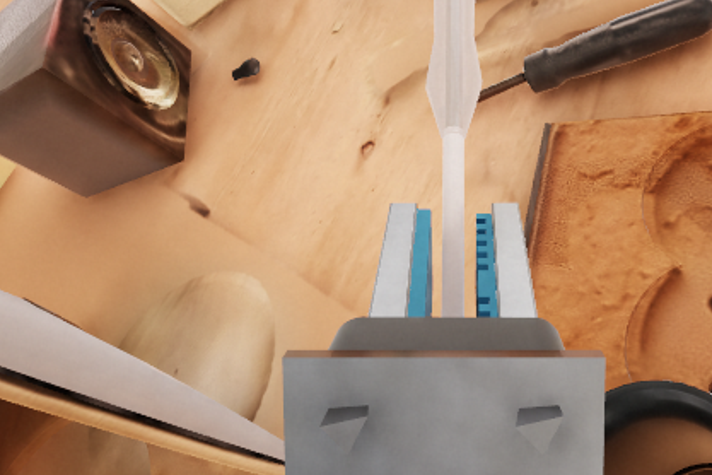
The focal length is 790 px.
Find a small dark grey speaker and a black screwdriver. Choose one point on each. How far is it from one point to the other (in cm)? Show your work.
Small dark grey speaker: pixel (69, 98), depth: about 42.3 cm
Black screwdriver: pixel (577, 60), depth: about 35.0 cm
Gap in the image plane: about 26.2 cm
Depth gap = 42.3 - 35.0 = 7.3 cm
Straight-line distance = sqrt(gap in the image plane^2 + depth gap^2) = sqrt(26.2^2 + 7.3^2) = 27.2 cm
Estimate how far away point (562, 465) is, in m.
0.067
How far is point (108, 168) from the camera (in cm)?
47.9
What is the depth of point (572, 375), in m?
0.066
